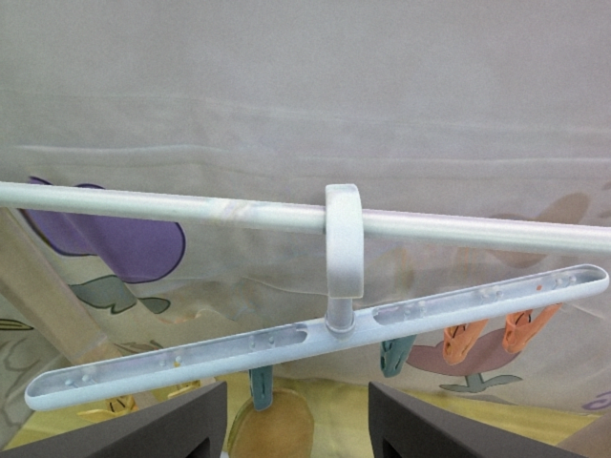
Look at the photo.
> Check: the spot at (x=503, y=246) nearer than 7 centimeters to camera? Answer yes or no.
No.
> What's the range from the camera to the clothes hanger at (x=191, y=361)?
18.1 centimeters.
> Compared with the wooden drying rack at (x=58, y=302), is the spot at (x=1, y=185) closer to the camera? Answer yes or no.
Yes.
> What's the spatial distance between the clothes hanger at (x=191, y=361) and the spot at (x=213, y=362)?
2.9 centimeters.
> Depth to the spot at (x=213, y=362), please.
16.2 centimeters.
> What depth would a depth sensor at the camera report for the spot at (x=87, y=333)?
23.1 centimeters.
